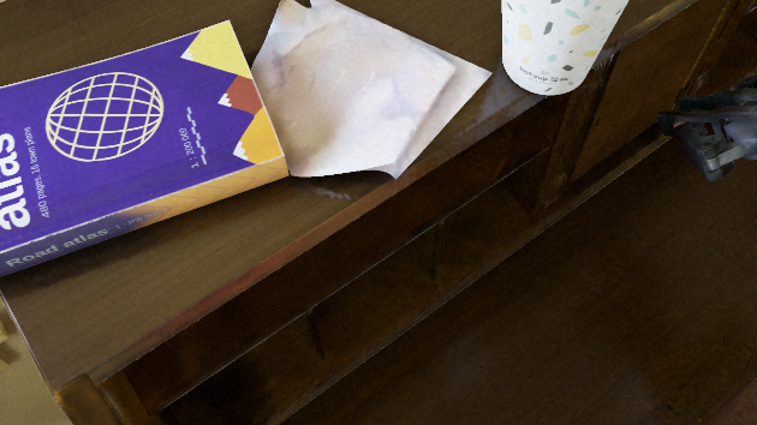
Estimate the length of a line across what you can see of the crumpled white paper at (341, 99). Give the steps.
Physical size ≈ 12.6 cm
Endpoints: (255, 58), (430, 142)
Apparent size = √((430 - 255)² + (142 - 58)²) = 194 px
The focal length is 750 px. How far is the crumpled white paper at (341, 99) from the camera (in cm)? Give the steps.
Depth = focal length · physical size / apparent size = 750 · 12.6 / 194 = 48.7 cm
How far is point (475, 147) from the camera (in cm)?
61.0
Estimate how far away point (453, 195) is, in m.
0.585
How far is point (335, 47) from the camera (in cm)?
49.3
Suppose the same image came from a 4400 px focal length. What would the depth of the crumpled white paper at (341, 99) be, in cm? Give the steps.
Depth = focal length · physical size / apparent size = 4400 · 12.6 / 194 = 285.8 cm
